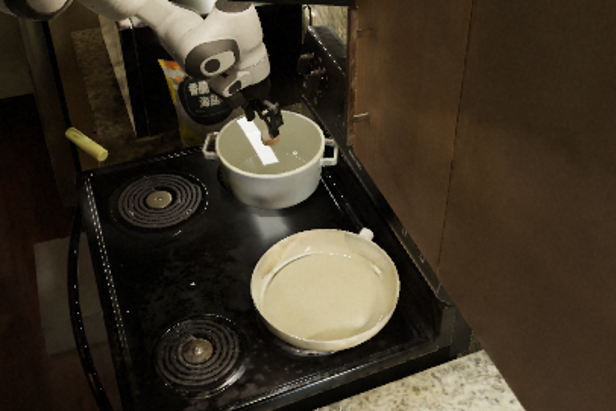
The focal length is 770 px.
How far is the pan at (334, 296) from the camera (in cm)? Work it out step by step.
Real span: about 29.0 cm
Edge pixels: (250, 290), (399, 290)
Apparent span = 399 - 250 = 149 px
Distance from the camera = focal length * real span / apparent span = 770 * 29.0 / 149 = 149.9 cm
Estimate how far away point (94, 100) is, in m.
2.179
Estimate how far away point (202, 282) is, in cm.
156.1
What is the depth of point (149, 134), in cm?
205.9
